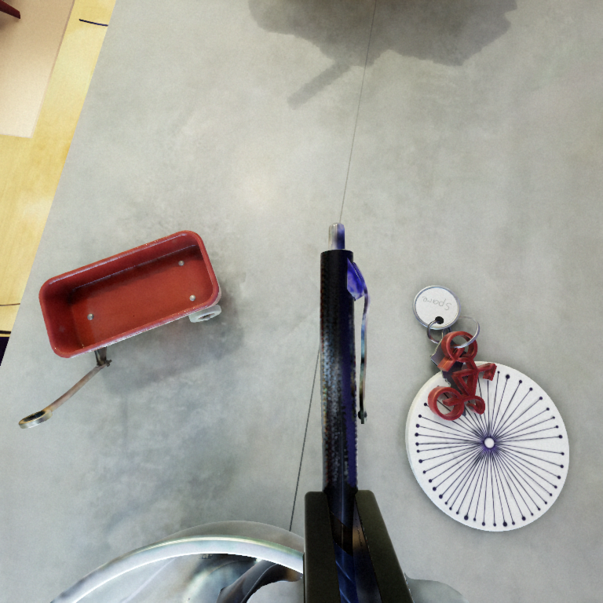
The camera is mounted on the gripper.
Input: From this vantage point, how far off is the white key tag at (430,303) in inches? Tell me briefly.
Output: Roughly 8.0 in.
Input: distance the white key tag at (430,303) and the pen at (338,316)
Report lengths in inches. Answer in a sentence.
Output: I'd say 5.5 in.
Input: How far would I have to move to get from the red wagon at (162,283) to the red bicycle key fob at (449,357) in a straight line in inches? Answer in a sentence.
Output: The distance is about 7.6 in.
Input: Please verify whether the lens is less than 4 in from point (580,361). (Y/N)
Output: N
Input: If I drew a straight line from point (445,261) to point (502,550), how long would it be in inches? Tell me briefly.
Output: Estimated: 7.6 in.
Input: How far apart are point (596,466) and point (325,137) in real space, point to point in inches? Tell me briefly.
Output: About 11.8 in apart.
